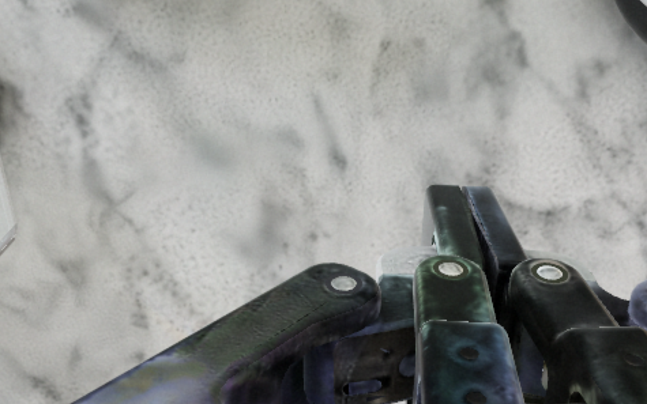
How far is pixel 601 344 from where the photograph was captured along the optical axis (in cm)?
10.1

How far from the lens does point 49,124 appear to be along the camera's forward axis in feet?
0.962

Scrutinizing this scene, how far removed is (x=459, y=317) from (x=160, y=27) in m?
0.205

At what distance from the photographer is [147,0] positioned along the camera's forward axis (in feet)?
0.914

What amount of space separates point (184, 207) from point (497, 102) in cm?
13.0

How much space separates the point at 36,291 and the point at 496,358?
259 mm

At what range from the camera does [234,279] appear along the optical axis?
0.314 meters

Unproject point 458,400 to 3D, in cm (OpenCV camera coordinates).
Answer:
(1.6, 2.3, 8.9)

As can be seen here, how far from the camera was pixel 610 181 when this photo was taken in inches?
11.86

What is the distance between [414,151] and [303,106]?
4.7 centimetres

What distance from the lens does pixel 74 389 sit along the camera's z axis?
1.079 feet

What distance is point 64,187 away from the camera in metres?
0.301

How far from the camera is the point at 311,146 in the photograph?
29.6cm

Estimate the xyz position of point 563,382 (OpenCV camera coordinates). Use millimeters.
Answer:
(33, 25, 106)

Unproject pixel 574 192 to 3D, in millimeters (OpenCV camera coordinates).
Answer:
(100, -4, 303)

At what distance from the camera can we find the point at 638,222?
30.7cm
